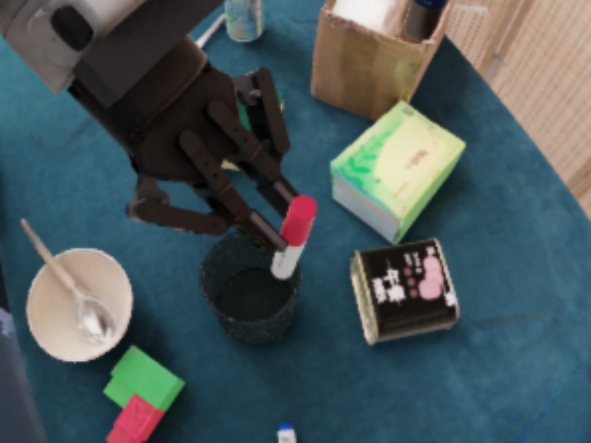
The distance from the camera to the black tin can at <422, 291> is 478mm.
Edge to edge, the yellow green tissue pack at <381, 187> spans 112mm.
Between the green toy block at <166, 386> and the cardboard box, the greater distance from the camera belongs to the cardboard box.
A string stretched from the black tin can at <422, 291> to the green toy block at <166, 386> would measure 266mm.
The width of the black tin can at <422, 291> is 100mm.
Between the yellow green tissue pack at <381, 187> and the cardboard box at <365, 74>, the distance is 143mm.
